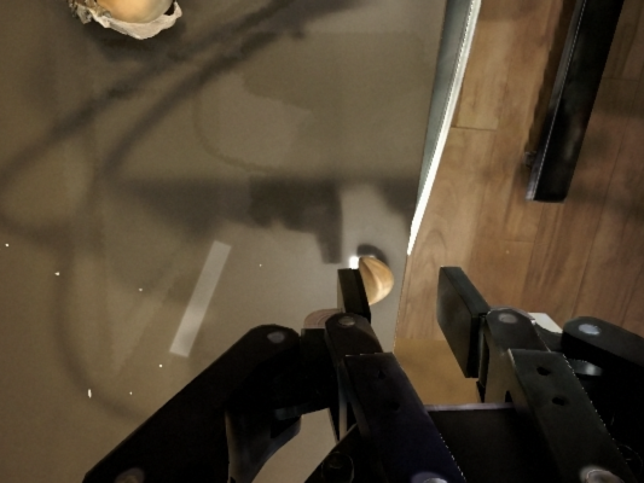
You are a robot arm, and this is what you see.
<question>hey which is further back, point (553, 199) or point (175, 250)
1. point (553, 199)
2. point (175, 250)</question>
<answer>1.</answer>
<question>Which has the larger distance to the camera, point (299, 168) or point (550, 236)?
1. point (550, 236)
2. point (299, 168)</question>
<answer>1.</answer>
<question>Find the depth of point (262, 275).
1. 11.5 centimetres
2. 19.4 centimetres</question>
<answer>2.</answer>
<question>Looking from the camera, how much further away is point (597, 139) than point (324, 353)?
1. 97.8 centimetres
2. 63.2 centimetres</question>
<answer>1.</answer>
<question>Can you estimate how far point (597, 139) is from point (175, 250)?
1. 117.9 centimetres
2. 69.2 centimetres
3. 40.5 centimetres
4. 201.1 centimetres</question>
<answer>1.</answer>
